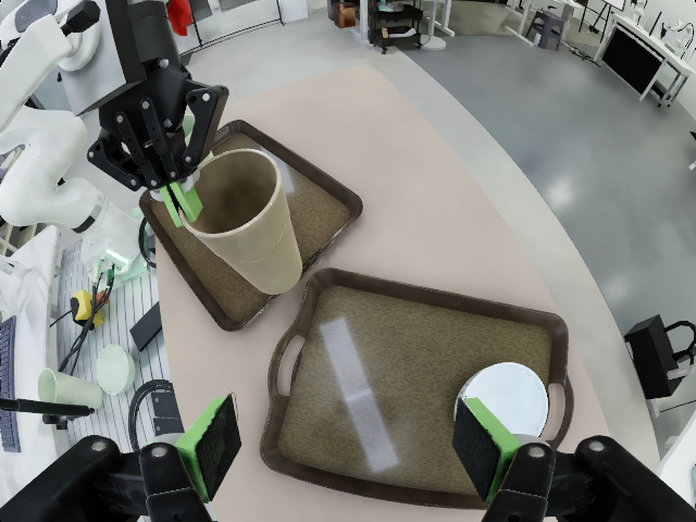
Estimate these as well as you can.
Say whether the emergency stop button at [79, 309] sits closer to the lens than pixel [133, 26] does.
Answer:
no
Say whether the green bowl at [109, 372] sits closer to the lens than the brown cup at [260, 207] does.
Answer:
no
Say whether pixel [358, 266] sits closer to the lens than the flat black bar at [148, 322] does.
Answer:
yes
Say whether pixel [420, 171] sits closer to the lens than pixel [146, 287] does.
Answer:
yes
